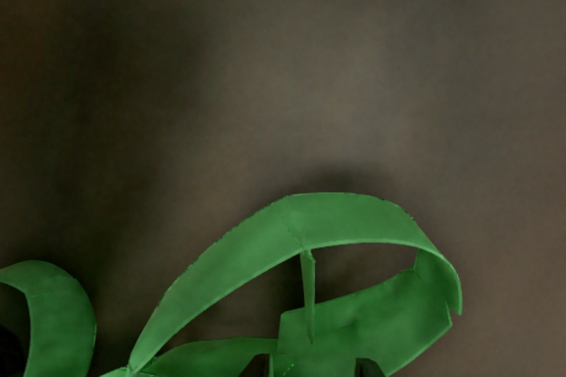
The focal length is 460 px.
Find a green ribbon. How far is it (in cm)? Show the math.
Position in the image: (394, 330)
Opposite edges: (171, 284), (461, 284)
Span in the image = 461 - 171 = 290 px
Actual span ≈ 5.9 cm
Depth = focal length * actual span / span in the image = 460 * 5.9 / 290 = 9.4 cm
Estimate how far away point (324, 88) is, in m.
0.113
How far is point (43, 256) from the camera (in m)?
0.141
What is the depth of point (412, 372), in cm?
12.4
